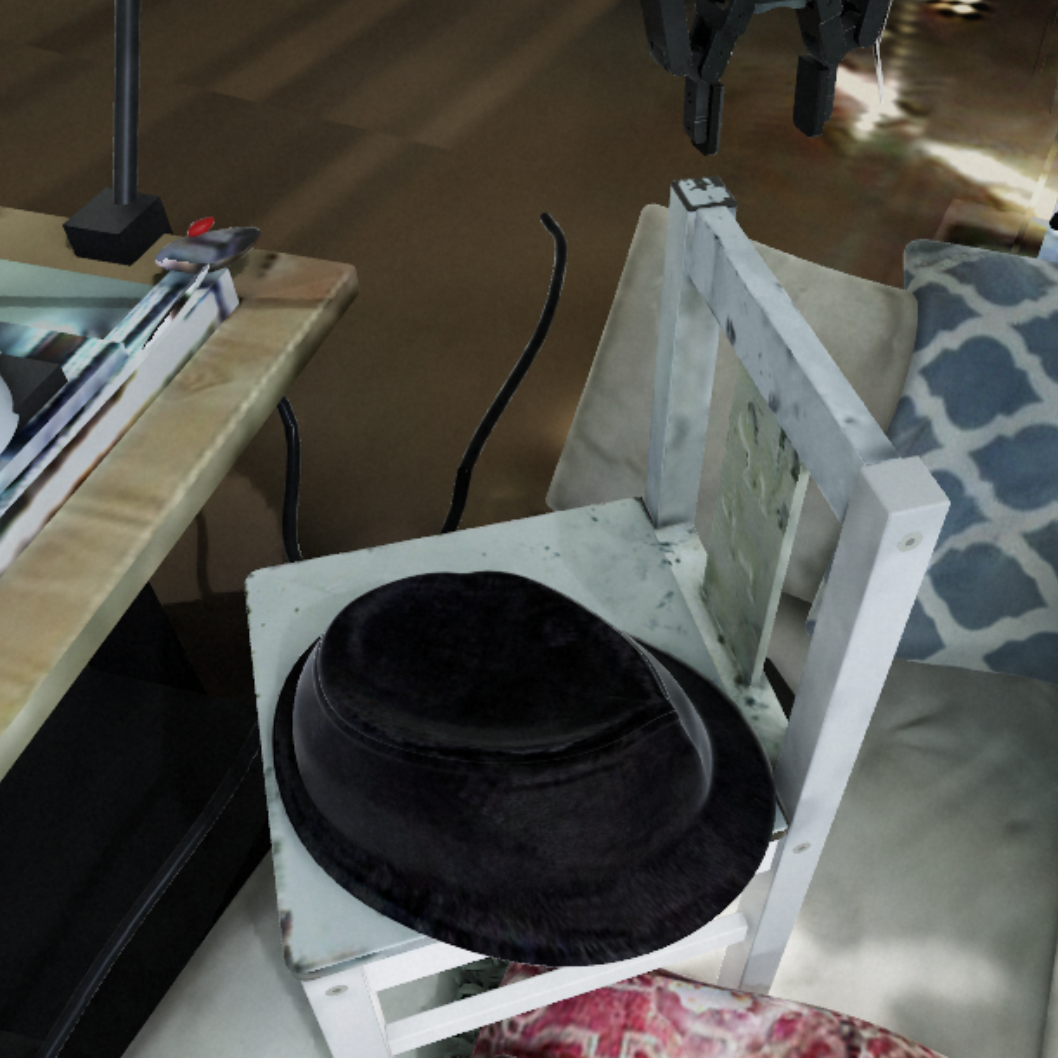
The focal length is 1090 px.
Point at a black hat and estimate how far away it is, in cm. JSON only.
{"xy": [402, 717], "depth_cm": 51.5}
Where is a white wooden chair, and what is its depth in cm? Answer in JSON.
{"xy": [818, 433], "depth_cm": 48.6}
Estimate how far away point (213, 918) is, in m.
1.076
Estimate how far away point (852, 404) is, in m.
0.476
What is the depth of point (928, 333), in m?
1.009
